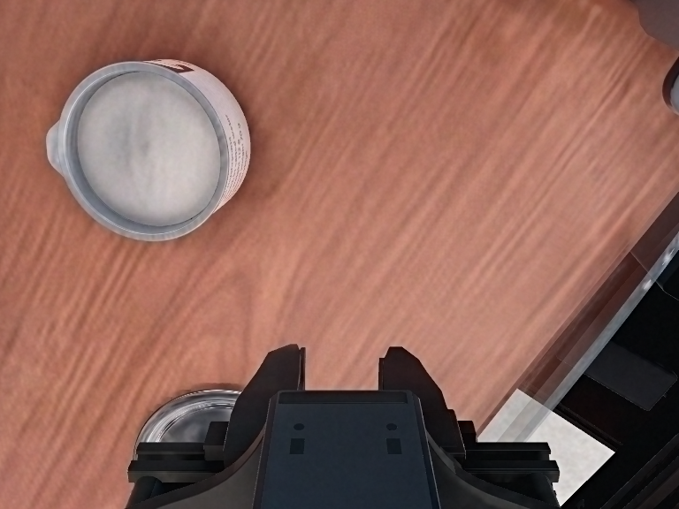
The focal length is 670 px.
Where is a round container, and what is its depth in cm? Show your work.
Position in the image: (113, 156)
Edge pixels: (81, 206), (221, 81)
Span in the image = √((221 − 81)² + (206 − 81)²) = 188 px
True span ≈ 7.2 cm
Distance = focal length × true span ÷ span in the image = 670 × 7.2 ÷ 188 = 25.7 cm
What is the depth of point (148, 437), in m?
0.322
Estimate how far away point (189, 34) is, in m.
0.261
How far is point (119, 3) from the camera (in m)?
0.261
